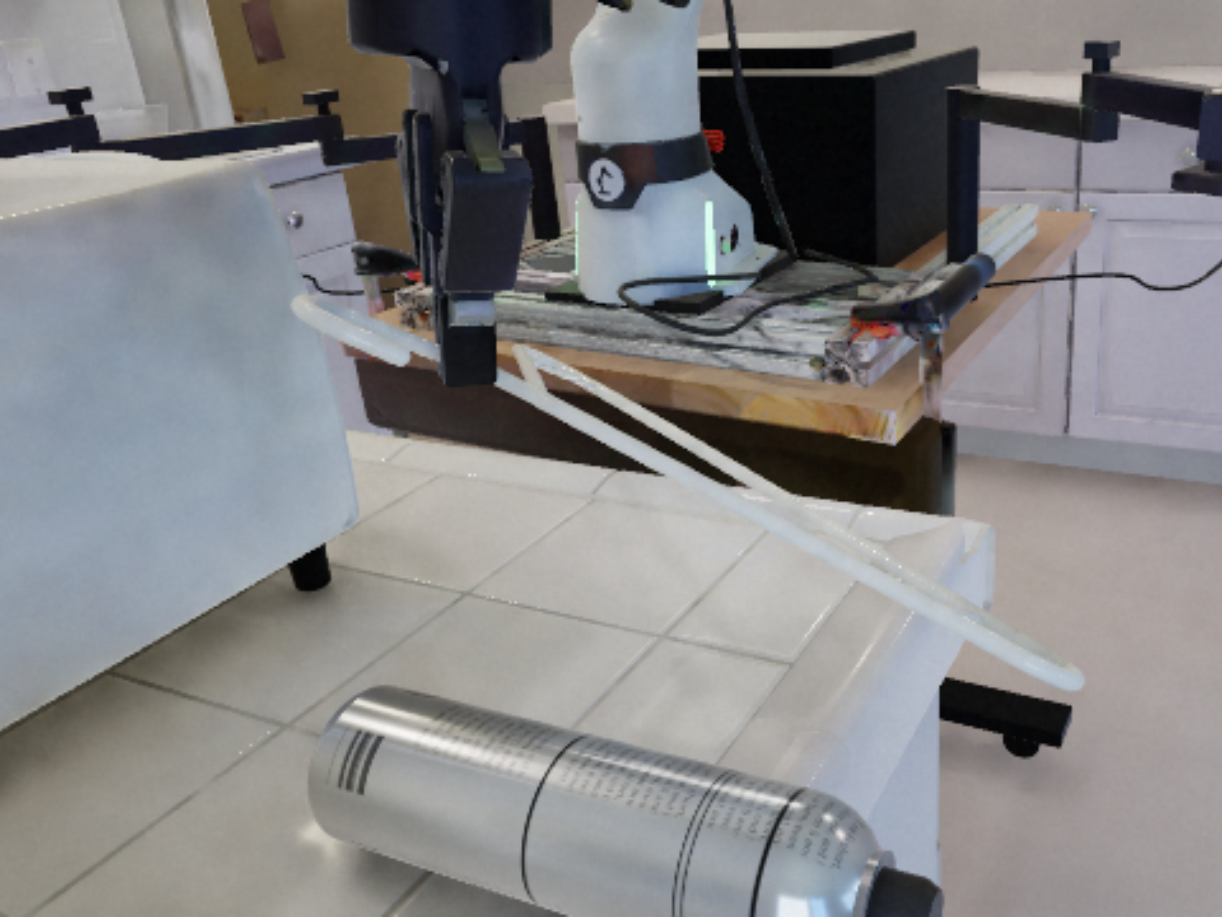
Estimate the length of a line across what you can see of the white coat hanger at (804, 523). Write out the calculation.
Physical size ~ 27.8 cm
Edges: (519, 368), (1084, 675)
Size in pixels = sqrt((1084 - 519)**2 + (675 - 368)**2) = 643 px
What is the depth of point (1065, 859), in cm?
158.5
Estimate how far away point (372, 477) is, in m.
0.680
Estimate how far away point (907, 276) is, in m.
1.084
